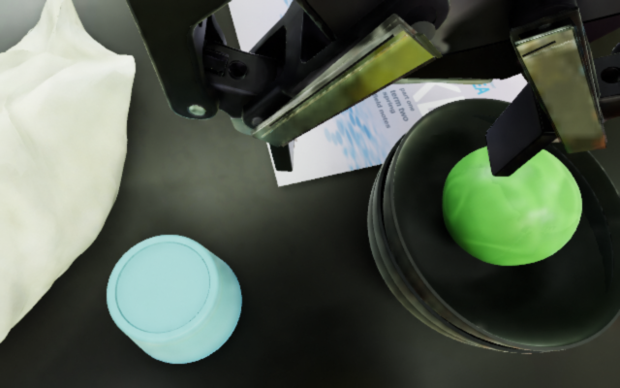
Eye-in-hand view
Looking at this photo, what's the depth of the green ball located at (505,210)? Reply in plain English.
About 21.3 cm.
What is the depth value of the black bowl located at (371,234)? Reply in plain English.
Estimated at 25.2 cm.
checking depth order, the surface at (542,187) or the surface at (119,249) nearer the camera? Reply in plain English.
The surface at (542,187) is the nearer one.
depth from camera for the blue cup located at (162,274)
Reply in plain English.
Somewhere near 19.3 cm.
The surface at (407,93) — depth? Reply in plain English.
I'd estimate 37.0 cm.
So is the surface at (494,105) further from the camera than 60 cm, would you say?
No
Identify the one closer to the camera: the surface at (371,259) or the surface at (525,232). Reply in plain English.
the surface at (525,232)
Can you tell how far the surface at (358,318) is from the camera? Reply in plain English.
About 28.0 cm.
